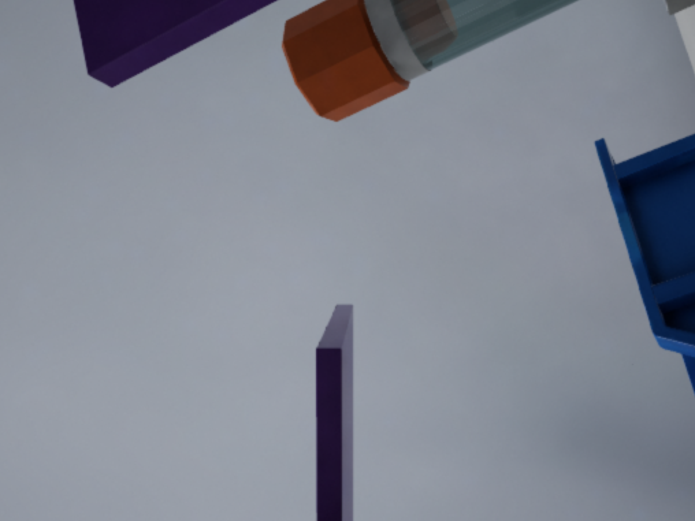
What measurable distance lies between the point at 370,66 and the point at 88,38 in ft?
0.326

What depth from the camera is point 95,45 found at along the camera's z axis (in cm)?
12.5

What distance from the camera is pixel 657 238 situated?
450 millimetres

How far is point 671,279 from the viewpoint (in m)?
0.421

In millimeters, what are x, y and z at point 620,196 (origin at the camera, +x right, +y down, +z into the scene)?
(137, -32, 468)

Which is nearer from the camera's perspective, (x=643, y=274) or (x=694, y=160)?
(x=643, y=274)

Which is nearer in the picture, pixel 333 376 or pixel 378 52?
pixel 333 376

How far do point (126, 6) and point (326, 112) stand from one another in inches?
4.06

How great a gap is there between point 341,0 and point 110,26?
0.341 ft

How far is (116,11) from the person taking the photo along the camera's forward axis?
0.124 metres

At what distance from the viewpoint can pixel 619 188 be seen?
47.2 cm

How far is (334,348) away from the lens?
0.593ft

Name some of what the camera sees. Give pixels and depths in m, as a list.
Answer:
- cover (330, 384): 0.181 m
- orange cap (330, 69): 0.216 m
- blue bin (677, 231): 0.446 m

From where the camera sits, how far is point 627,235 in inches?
17.67

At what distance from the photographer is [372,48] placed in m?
0.212

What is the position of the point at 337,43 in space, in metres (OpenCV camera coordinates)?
(-0.002, -0.050, 0.215)

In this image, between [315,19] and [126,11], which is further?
[315,19]
